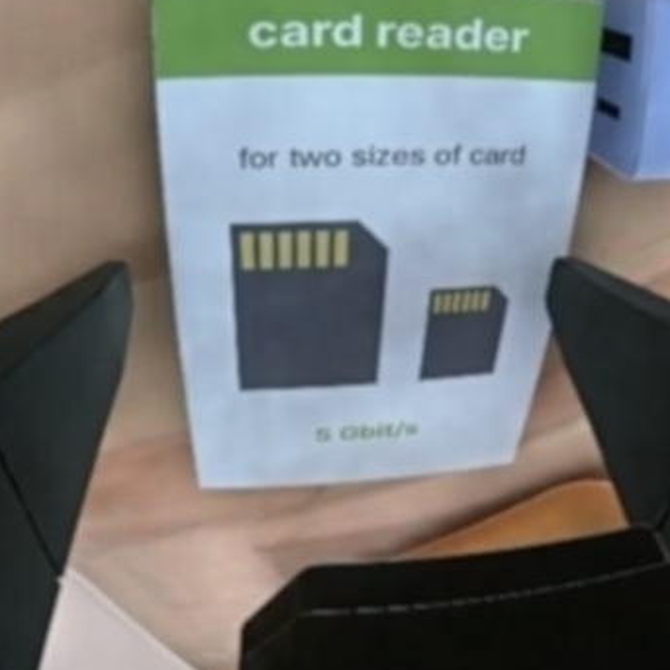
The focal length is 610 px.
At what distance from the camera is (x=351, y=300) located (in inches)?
4.70

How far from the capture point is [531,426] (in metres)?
0.170

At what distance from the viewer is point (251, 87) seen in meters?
0.093

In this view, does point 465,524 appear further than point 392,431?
Yes

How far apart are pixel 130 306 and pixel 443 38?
0.073 metres

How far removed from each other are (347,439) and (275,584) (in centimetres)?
8.8

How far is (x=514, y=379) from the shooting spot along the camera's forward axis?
0.453 ft

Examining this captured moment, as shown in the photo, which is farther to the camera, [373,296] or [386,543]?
[386,543]

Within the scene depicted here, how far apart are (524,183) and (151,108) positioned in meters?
0.073

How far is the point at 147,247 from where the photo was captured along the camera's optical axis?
122mm

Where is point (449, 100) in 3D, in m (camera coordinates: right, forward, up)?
(0.020, 0.099, 0.040)

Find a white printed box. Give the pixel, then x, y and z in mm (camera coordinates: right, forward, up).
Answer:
(390, 335), at (11, 126, 0)

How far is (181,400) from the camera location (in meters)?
0.147

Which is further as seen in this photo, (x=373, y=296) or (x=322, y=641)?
(x=373, y=296)

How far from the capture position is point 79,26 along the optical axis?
9.4 centimetres

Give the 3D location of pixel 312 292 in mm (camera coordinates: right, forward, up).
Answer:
(-4, 117, 8)

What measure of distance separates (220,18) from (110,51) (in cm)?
2.7

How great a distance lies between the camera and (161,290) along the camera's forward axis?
0.129 metres
